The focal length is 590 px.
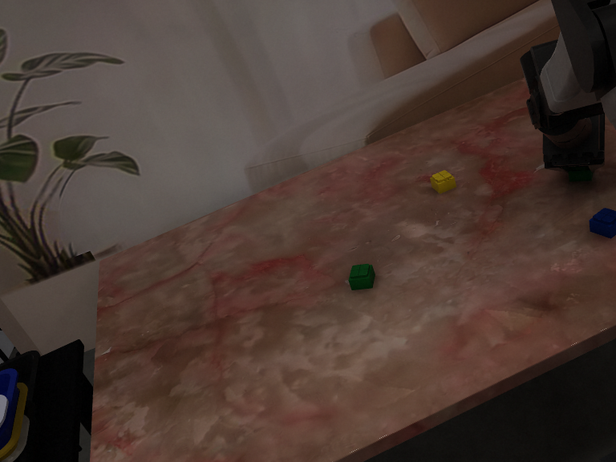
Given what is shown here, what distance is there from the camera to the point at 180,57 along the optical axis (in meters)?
1.101

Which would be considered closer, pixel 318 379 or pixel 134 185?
pixel 318 379

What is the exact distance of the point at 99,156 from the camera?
1155 mm

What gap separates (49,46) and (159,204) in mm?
355

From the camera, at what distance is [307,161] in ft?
4.174

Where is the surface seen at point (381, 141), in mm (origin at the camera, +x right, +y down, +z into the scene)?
(158, -192, 1271)

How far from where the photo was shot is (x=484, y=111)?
1.232 m

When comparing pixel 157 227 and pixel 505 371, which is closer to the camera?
pixel 505 371

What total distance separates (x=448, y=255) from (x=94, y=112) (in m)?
0.709

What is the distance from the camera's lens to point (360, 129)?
1268 millimetres

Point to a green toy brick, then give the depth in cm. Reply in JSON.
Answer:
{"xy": [357, 278], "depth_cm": 85.7}

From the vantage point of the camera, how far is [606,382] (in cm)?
147.0

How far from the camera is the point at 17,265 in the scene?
1.215 metres

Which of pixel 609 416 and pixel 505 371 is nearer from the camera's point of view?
pixel 505 371

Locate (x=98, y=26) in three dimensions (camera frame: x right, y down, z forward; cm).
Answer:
(-37.2, -36.2, 104.9)

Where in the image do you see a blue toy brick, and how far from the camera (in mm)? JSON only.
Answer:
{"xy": [597, 224], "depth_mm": 792}

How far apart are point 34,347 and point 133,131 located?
21.63 inches

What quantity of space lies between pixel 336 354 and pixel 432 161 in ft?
1.648

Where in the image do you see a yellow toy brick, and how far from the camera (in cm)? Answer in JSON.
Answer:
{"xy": [444, 179], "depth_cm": 100.9}

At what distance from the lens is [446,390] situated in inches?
26.11
